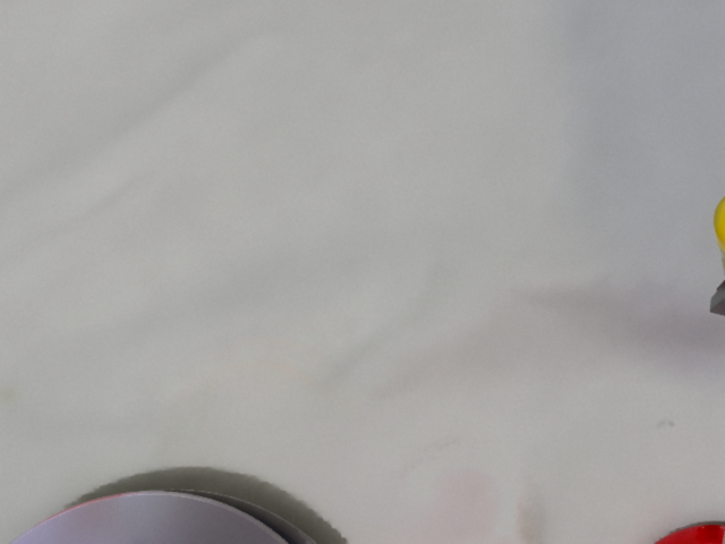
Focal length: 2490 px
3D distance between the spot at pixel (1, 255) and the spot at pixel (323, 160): 12.5 centimeters.
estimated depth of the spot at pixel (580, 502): 82.9 centimeters.
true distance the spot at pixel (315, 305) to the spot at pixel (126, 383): 7.3 centimeters.
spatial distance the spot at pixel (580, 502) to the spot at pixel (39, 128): 26.2 centimeters.
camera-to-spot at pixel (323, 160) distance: 91.1 centimeters.
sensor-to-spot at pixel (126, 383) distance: 88.6 centimeters.
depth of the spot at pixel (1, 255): 92.1 centimeters.
